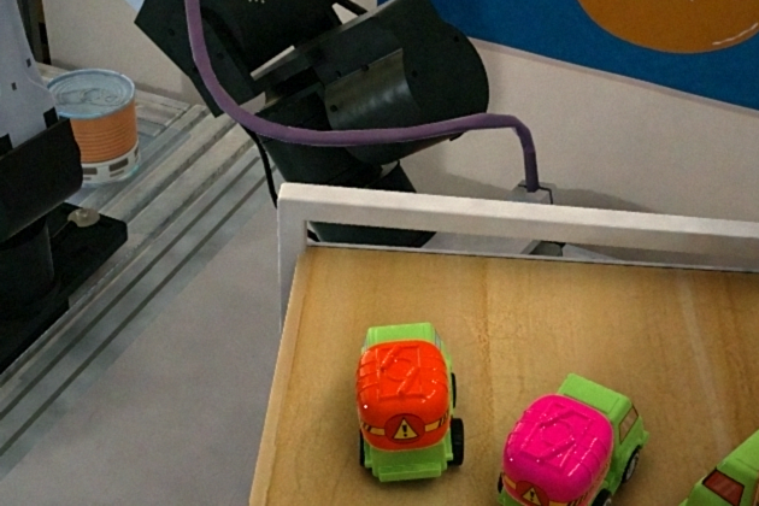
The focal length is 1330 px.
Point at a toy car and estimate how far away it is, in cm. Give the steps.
Pixel: (422, 419)
Opposite edges: (405, 324), (413, 479)
Size in pixels = √((413 − 405)² + (479 − 324)²) = 155 px
Actual size ≈ 4.5 cm
Distance = focal length × actual size / size in pixels = 1330 × 4.5 / 155 = 38.6 cm
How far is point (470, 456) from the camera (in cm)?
39.8
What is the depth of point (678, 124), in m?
1.054
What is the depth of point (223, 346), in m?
0.936
